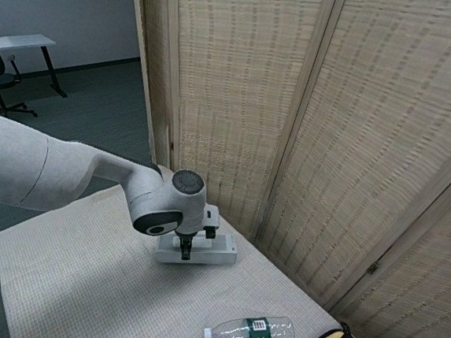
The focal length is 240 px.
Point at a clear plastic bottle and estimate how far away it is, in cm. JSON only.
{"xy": [246, 330], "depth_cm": 58.5}
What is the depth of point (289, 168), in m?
0.956
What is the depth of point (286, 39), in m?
0.738
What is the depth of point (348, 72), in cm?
64.9
